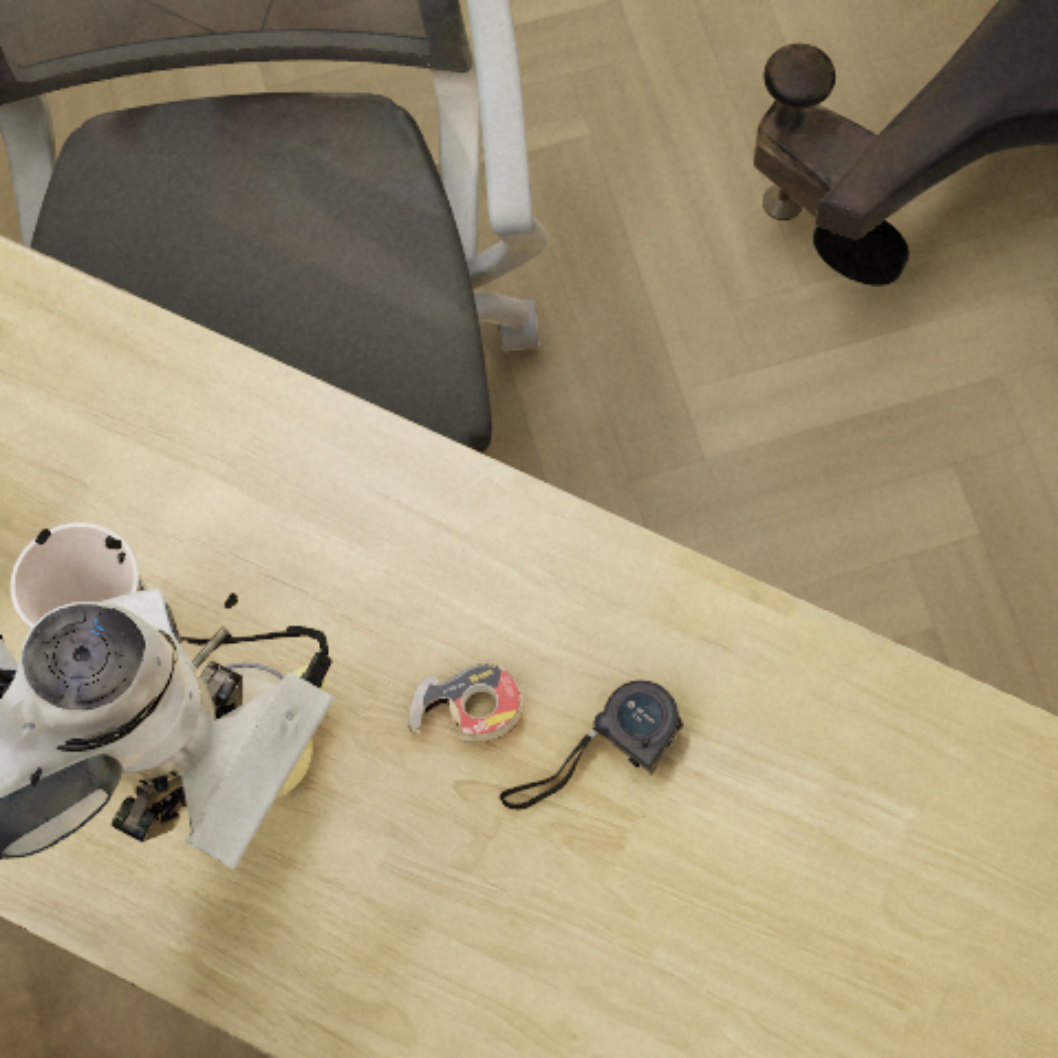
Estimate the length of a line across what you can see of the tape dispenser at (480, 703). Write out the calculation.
Actual span ~ 8.8 cm
Endpoints: (412, 703), (522, 703)
Apparent span = 522 - 412 = 110 px
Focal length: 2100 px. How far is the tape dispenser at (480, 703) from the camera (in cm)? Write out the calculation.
Depth = focal length * actual span / apparent span = 2100 * 8.8 / 110 = 168.0 cm
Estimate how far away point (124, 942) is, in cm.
163.4
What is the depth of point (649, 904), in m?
1.656
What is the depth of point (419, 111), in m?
2.706
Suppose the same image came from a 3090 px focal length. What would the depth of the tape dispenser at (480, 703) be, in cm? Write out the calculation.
Depth = focal length * actual span / apparent span = 3090 * 8.8 / 110 = 247.2 cm
